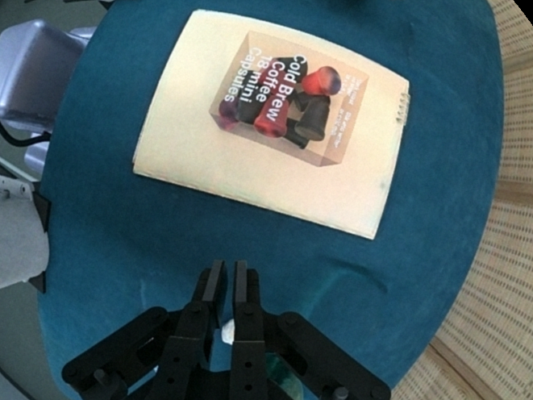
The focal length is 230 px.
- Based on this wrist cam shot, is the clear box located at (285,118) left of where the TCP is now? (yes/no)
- No.
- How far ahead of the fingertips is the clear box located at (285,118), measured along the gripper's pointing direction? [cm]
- 7.6 centimetres.
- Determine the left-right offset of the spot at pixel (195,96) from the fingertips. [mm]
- 51 millimetres left.
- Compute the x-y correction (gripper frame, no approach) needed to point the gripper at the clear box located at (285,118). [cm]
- 3.9 centimetres right / 8.9 centimetres up.
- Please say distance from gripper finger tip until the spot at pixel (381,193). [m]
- 0.206 metres.
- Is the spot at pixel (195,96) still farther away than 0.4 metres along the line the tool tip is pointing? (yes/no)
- No.
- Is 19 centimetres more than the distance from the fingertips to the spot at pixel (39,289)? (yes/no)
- No.
